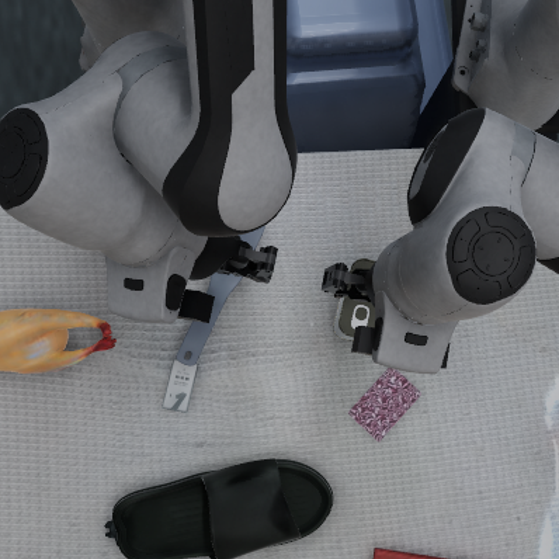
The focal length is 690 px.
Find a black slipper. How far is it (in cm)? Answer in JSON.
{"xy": [218, 528], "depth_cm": 79.9}
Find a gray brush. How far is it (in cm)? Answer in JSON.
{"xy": [225, 285], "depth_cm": 88.1}
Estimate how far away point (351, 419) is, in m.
0.920
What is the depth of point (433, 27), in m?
1.433
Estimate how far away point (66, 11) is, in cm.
164.9
